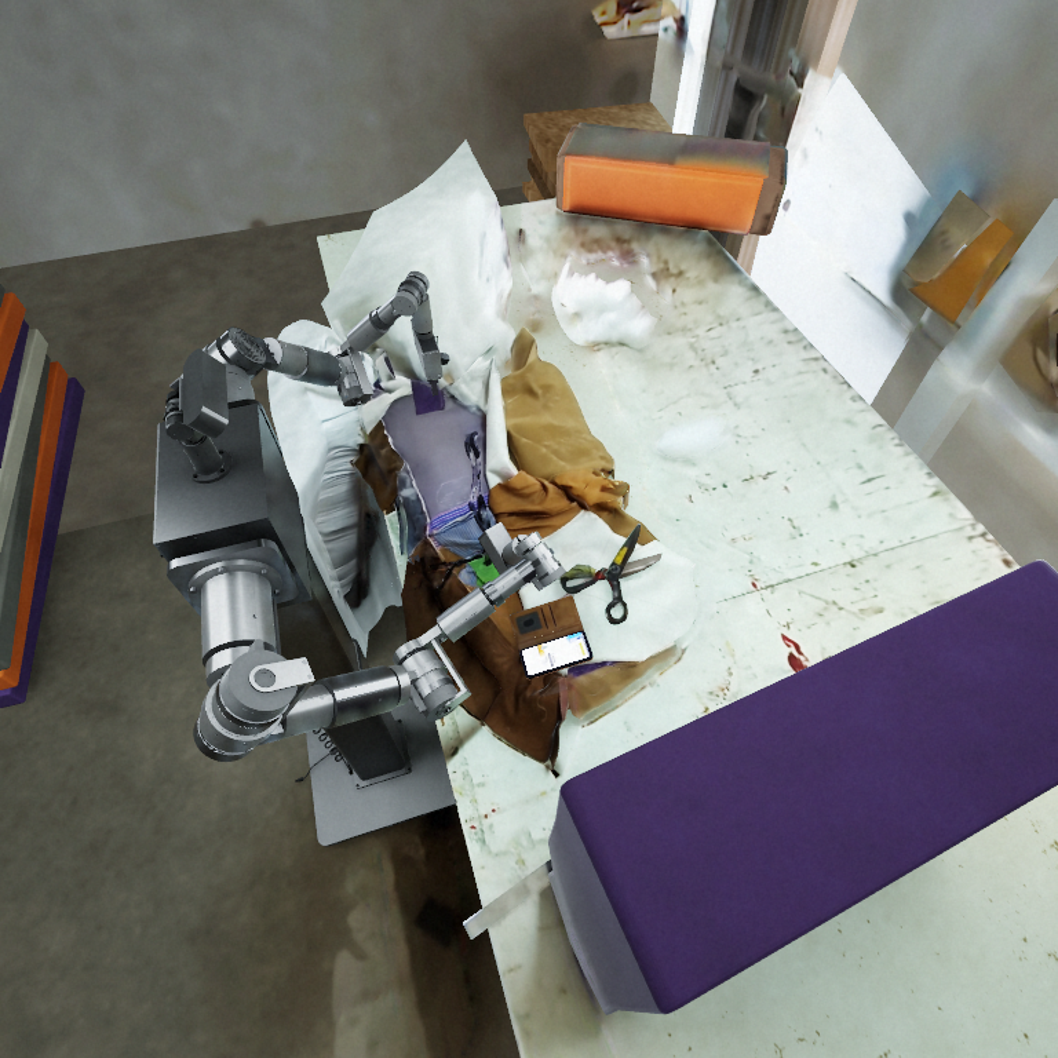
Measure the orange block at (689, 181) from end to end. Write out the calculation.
Physical size ≈ 90.5 cm
Edges: (556, 167), (783, 191)
Apparent size = √((783 - 556)² + (191 - 167)²) = 228 px
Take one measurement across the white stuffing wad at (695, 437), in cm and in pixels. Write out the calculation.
Physical size ≈ 21.7 cm
Edges: (657, 450), (723, 429)
Apparent size = √((723 - 657)² + (450 - 429)²) = 69 px
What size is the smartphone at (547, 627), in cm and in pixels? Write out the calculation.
Physical size ≈ 16.8 cm
Edges: (540, 604), (560, 669)
Apparent size = √((560 - 540)² + (669 - 604)²) = 68 px
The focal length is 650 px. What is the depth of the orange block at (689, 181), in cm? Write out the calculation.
Distance = focal length · physical size / apparent size = 650 · 90.5 / 228 = 258.0 cm
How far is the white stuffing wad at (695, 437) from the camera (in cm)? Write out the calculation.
Distance = focal length · physical size / apparent size = 650 · 21.7 / 69 = 204.4 cm
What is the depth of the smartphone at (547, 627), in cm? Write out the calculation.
Distance = focal length · physical size / apparent size = 650 · 16.8 / 68 = 160.6 cm
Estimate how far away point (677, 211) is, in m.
2.669
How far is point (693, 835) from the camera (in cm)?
72.0
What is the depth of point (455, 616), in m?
1.243
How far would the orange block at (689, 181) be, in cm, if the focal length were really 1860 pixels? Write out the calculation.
Distance = focal length · physical size / apparent size = 1860 · 90.5 / 228 = 738.3 cm
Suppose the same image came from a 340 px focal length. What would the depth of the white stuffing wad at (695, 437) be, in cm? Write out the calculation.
Distance = focal length · physical size / apparent size = 340 · 21.7 / 69 = 106.9 cm
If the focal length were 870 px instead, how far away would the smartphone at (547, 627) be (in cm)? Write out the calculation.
Distance = focal length · physical size / apparent size = 870 · 16.8 / 68 = 214.9 cm
